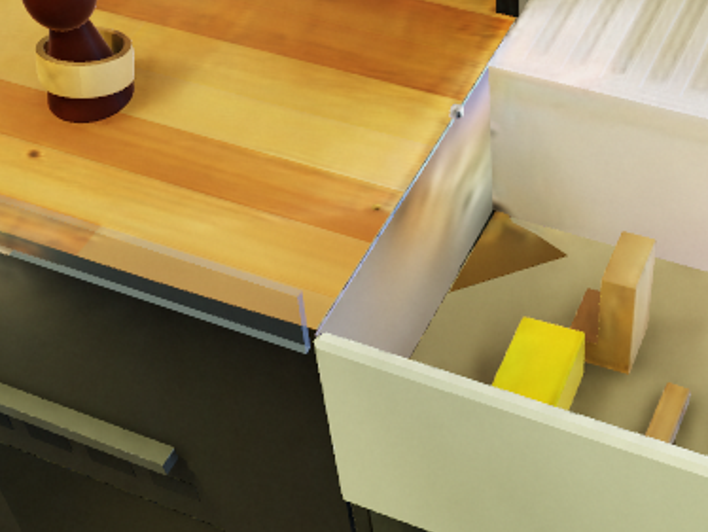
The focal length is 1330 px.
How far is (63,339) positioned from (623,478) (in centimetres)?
28.5

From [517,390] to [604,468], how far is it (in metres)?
0.087

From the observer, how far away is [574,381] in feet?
1.840

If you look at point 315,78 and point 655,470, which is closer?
point 655,470

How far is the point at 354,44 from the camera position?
602 millimetres

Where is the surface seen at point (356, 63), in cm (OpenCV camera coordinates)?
(0.1, -9.1, 59.3)

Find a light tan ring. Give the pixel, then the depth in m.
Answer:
(118, 65), 0.569 m

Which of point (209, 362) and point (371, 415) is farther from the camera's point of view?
point (209, 362)

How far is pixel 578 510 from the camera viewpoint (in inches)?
19.11

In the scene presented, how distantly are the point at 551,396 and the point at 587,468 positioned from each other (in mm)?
76

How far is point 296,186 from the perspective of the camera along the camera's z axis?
543 millimetres

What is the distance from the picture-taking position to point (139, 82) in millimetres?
598

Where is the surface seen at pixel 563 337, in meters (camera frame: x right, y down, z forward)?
(0.088, 0.030, 0.557)

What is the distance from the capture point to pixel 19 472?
2.508ft

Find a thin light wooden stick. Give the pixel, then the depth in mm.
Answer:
(669,419), 546 mm

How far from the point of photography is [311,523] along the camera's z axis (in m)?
0.643

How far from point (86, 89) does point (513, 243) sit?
21.2cm

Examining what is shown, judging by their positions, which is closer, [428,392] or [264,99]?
[428,392]

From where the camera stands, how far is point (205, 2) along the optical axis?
63.4 centimetres
